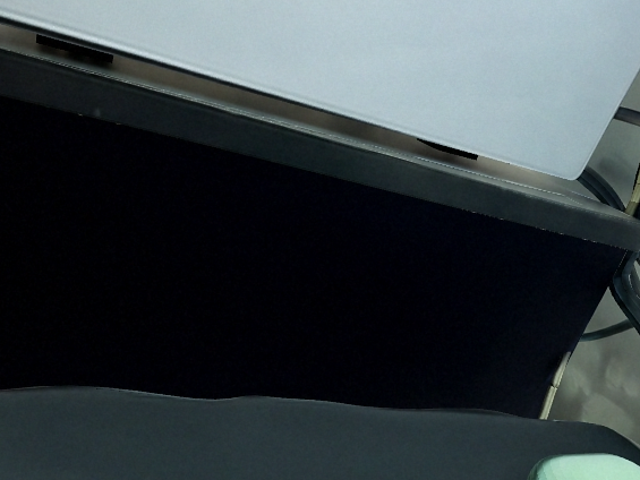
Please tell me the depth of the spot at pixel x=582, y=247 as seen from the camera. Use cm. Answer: 22.9
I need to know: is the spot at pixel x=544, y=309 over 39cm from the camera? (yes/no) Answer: No
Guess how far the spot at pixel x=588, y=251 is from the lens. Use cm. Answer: 23.2
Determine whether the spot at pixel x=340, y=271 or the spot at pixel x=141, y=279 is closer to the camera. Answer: spot at pixel x=141, y=279
